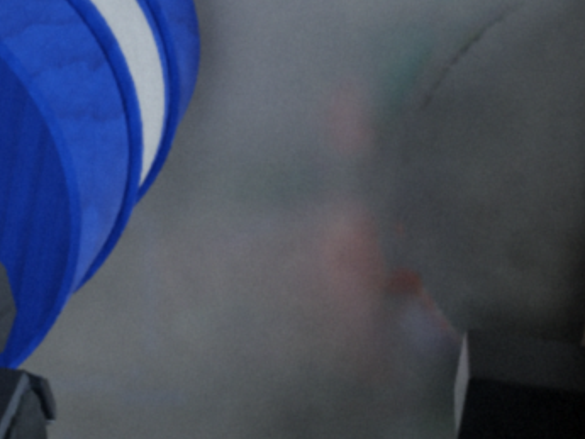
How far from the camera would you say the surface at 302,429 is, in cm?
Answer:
26.4 cm
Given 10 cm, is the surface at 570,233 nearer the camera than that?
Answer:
No
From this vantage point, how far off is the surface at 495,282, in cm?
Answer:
24.8 cm
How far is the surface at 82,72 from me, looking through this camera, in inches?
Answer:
6.5 in
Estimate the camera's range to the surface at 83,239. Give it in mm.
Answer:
159 mm
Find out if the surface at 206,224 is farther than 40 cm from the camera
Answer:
No
